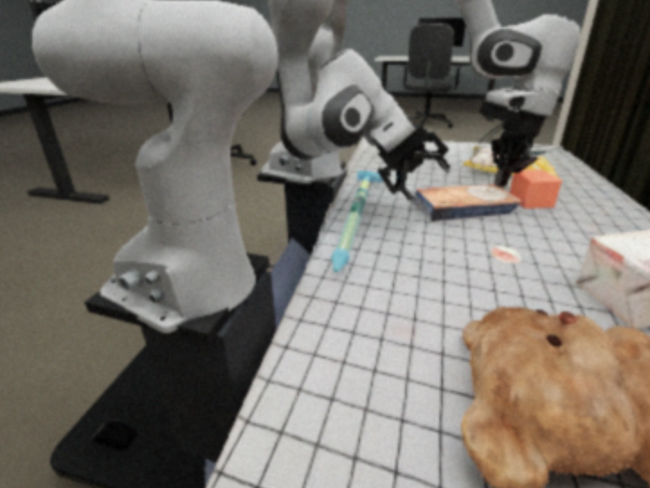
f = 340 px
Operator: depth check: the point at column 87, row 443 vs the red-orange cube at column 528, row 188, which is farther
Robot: The point at column 87, row 443
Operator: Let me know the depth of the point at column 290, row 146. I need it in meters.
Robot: About 0.61 m
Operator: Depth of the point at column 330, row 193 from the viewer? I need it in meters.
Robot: About 0.89 m
